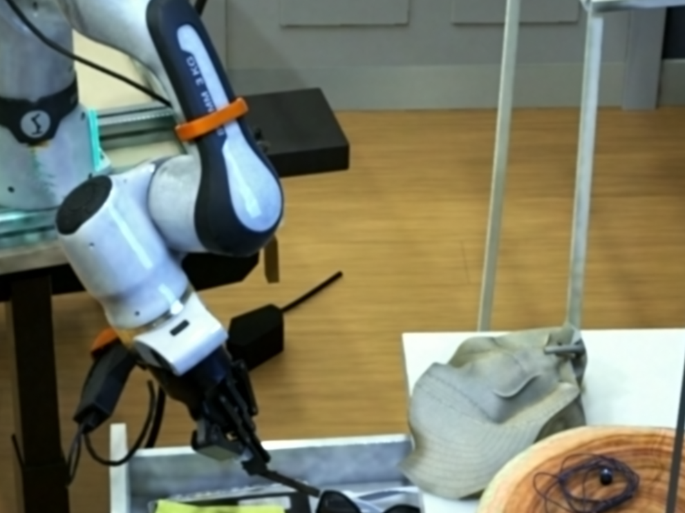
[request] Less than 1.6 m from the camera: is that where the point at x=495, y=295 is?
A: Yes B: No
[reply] B
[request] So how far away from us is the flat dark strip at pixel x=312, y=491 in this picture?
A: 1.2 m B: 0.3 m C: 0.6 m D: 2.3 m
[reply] D
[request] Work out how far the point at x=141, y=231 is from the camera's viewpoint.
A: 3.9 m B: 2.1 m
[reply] B
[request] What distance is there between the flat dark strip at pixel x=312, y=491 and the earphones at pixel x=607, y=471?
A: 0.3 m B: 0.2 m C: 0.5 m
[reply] A
